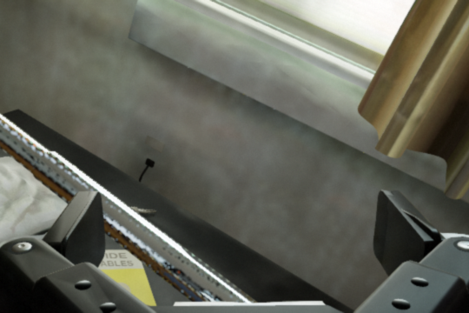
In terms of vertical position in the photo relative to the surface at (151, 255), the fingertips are further up.
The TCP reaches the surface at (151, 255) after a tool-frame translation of 1.7 inches left, 2.6 inches down and 3.5 inches forward.
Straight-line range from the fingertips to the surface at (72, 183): 6.1 inches.
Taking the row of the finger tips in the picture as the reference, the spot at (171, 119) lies above it.
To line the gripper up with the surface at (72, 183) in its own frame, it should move 3.6 inches left and 1.4 inches down.
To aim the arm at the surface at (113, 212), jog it 2.6 inches left and 1.9 inches down.
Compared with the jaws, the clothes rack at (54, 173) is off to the left.
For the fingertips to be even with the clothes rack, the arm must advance 4.9 inches.
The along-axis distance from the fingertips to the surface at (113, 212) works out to 4.1 inches.
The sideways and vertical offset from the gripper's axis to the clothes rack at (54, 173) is 4.1 inches left and 1.3 inches down.
